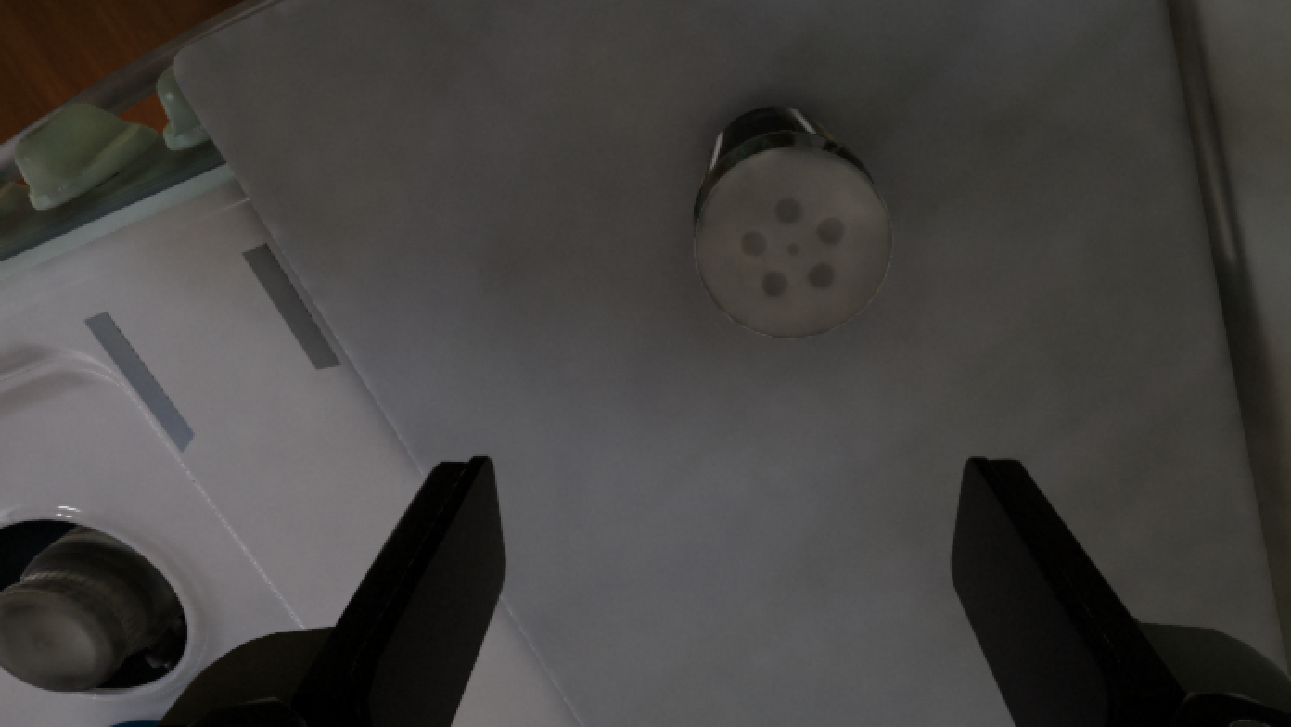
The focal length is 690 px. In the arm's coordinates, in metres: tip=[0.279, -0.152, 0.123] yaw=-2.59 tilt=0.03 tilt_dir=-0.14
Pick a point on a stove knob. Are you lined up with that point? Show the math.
Stove knob: at (62, 169)
Spot straight below the gripper: (727, 244)
Error right in the image ≈ -0.264 m
Error up in the image ≈ 0.016 m
Image right, in the arm's axes = (cos(yaw), sin(yaw)) = (cos(-2.59), sin(-2.59)) = (-0.852, -0.524)
Image up, in the arm's axes = (-sin(yaw), cos(yaw)) = (0.524, -0.852)
Move = error right * image right + error up * image up = -0.264 * (-0.852, -0.524) + 0.016 * (0.524, -0.852) = (0.233, 0.125) m
Target = tip + move = (0.279, -0.152) + (0.233, 0.125) = (0.512, -0.027) m
Length of the move = sqrt(0.233^2 + 0.125^2) = 0.264 m
Lined up (within 0.02 m)? 0.264 >= 0.02, so no
